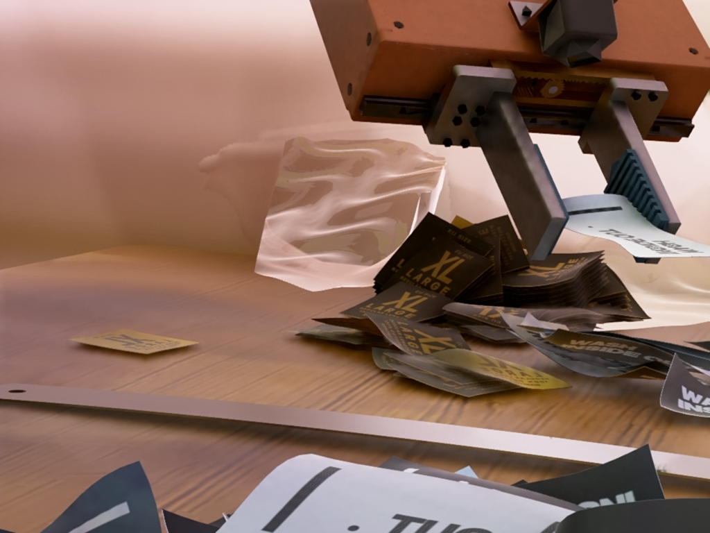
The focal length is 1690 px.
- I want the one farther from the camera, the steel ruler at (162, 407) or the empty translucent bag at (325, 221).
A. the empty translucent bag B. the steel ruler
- A
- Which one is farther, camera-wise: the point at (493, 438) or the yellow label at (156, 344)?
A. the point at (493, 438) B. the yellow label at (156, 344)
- B
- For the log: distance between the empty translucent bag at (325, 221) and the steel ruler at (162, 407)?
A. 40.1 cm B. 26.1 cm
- A
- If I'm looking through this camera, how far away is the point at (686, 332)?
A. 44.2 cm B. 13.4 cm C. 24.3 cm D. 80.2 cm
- D
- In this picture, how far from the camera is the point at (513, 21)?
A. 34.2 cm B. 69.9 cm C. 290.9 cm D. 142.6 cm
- B
